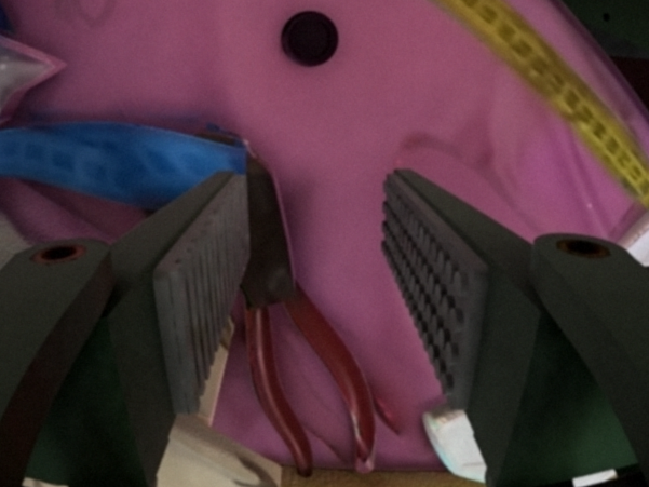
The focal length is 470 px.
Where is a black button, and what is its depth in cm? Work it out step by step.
Pixel: (300, 40)
Endpoints: (280, 38), (338, 38)
Apparent size = 338 − 280 = 58 px
Actual size ≈ 2.1 cm
Distance from the camera = focal length × actual size ÷ apparent size = 470 × 2.1 ÷ 58 = 17.0 cm
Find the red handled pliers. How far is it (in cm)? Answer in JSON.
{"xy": [268, 273], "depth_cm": 18.7}
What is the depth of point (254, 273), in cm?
18.7
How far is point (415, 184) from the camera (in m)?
0.10
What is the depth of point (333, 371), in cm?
20.4
